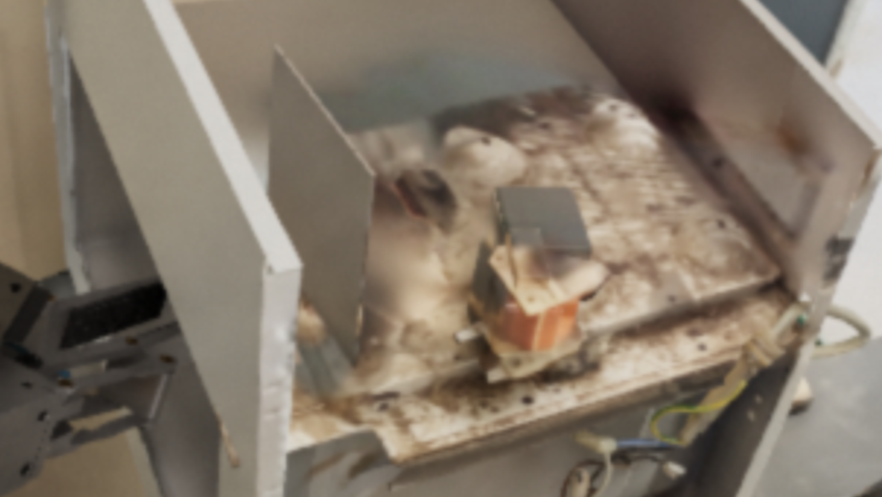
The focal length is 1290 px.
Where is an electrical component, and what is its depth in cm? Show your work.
Location: (524, 244)
Edges: (511, 379), (563, 187)
Apparent span = sqrt((563 - 511)^2 + (379 - 187)^2) = 199 px
True span ≈ 7.8 cm
Distance = focal length * true span / apparent span = 1290 * 7.8 / 199 = 50.6 cm
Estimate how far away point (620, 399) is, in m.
0.534
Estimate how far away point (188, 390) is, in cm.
68.7
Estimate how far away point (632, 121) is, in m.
0.651
